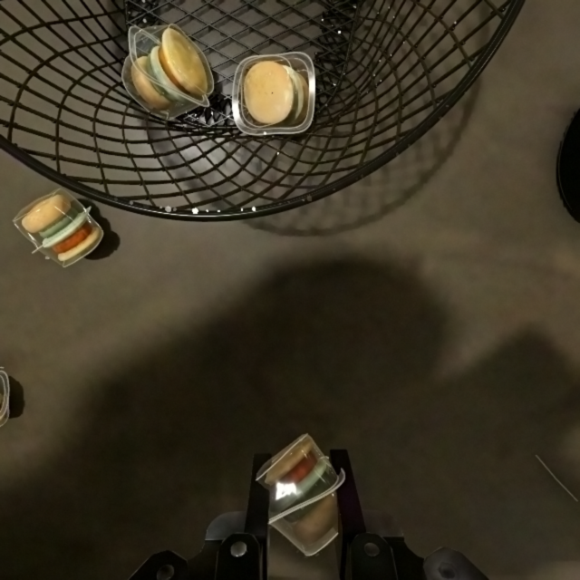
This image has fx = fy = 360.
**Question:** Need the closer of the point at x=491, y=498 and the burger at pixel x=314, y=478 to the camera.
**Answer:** It's the burger at pixel x=314, y=478.

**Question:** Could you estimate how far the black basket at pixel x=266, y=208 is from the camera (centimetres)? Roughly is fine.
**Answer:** Depth: 10 centimetres.

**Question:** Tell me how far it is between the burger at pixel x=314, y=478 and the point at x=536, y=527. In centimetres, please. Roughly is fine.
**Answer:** About 26 centimetres, straight-line.

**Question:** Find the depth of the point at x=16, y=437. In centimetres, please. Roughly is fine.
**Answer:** Looks like 25 centimetres.

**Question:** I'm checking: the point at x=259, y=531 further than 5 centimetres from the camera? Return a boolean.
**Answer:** True

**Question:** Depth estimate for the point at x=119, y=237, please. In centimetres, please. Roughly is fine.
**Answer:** It's 21 centimetres away.

